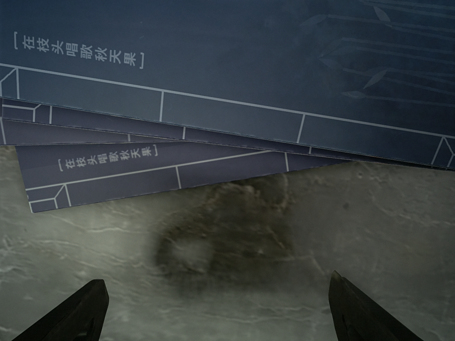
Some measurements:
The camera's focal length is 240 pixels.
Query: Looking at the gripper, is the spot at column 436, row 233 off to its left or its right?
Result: right
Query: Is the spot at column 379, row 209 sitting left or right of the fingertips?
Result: right
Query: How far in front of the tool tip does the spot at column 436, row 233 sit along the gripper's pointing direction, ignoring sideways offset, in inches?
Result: 1 inch
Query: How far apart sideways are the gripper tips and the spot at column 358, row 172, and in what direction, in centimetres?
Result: 7 centimetres right
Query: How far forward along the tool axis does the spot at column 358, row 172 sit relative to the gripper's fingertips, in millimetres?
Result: 41 millimetres
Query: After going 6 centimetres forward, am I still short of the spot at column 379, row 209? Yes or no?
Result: no
